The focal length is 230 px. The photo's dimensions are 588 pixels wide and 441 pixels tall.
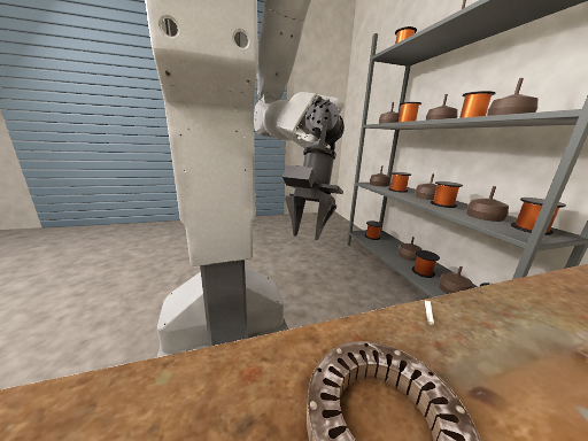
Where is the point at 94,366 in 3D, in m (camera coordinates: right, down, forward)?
(-0.913, 0.671, 1.063)

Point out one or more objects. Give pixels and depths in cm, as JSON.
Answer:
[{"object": "slotted metal ring", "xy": [341, 364], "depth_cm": 25.2}]

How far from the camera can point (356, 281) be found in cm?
177.9

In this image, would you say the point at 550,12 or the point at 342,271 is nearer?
the point at 550,12

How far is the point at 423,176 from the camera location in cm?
191.1

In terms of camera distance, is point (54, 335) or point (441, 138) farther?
point (441, 138)

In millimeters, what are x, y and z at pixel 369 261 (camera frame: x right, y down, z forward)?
(678, 368, 2092)

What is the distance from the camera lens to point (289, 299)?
1.560 meters

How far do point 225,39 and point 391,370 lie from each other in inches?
22.35

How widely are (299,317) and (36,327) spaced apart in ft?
4.716

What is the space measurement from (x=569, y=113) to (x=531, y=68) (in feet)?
2.102

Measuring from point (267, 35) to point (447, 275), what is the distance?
159.0 centimetres

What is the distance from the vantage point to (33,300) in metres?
1.459

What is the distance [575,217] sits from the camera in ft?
3.574

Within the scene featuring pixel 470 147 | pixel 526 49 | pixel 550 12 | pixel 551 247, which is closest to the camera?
pixel 551 247

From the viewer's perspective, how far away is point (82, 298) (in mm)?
1495

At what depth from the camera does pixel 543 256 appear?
120.9 cm

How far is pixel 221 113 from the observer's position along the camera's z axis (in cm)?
51.4
